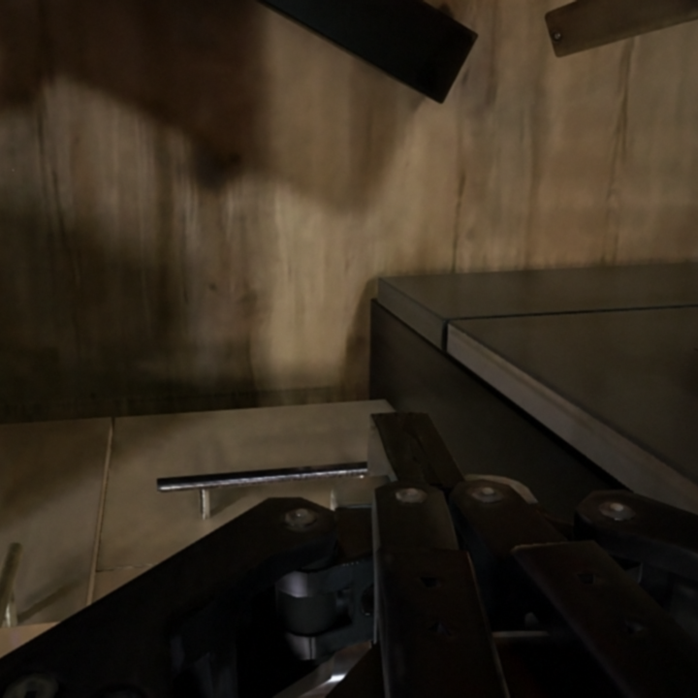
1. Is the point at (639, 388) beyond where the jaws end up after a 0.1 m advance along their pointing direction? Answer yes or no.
yes
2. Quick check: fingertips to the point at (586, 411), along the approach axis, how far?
Along the tool axis, the point at (586, 411) sits beyond the tool tip by 0.276 m.
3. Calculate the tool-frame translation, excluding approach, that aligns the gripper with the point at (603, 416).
The sideways and vertical offset from the gripper's axis to the point at (603, 416) is 0.177 m to the right and 0.100 m down.
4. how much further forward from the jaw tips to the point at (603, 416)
Along where the gripper points, the separation between its tips and the point at (603, 416) is 0.263 m.
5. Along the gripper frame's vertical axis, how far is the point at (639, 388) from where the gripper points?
In the tool frame, the vertical correction needed to align with the point at (639, 388) is 0.100 m down.
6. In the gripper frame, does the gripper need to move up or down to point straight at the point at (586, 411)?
In the gripper frame, the vertical direction toward the point at (586, 411) is down.
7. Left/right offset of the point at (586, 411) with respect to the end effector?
The off-center distance of the point at (586, 411) from the gripper centerline is 0.173 m to the right.
